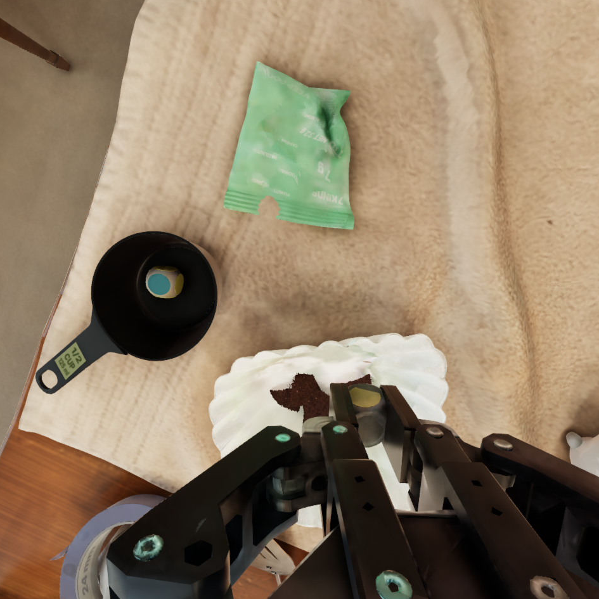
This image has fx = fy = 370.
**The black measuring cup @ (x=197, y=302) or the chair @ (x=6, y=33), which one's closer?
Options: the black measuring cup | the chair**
the black measuring cup

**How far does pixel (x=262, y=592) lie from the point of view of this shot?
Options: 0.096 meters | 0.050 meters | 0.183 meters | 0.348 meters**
0.348 meters

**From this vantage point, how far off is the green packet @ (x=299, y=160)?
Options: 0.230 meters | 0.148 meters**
0.230 meters

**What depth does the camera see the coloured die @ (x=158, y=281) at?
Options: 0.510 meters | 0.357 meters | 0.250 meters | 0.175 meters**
0.250 meters

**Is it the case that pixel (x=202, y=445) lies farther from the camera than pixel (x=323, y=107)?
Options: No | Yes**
Yes

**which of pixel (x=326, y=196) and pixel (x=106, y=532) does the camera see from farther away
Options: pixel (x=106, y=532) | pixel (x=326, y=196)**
pixel (x=106, y=532)

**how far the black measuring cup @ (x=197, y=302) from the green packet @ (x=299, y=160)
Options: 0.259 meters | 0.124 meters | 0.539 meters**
0.124 meters

